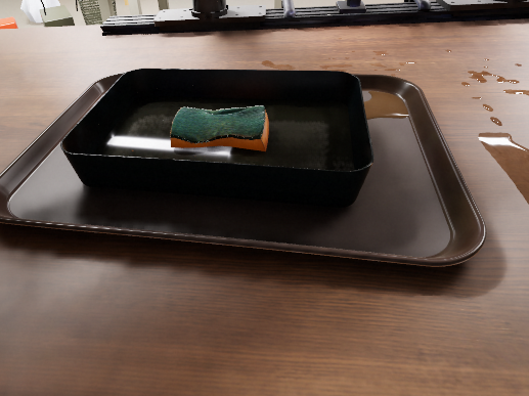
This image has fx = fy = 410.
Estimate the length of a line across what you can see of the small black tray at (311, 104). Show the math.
Real size ≈ 27.8 cm
Opposite edges: (67, 133), (371, 139)
Apparent size = √((371 - 67)² + (139 - 133)²) = 304 px
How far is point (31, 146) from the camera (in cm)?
42.2
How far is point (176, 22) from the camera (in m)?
0.722
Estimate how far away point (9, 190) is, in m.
0.381
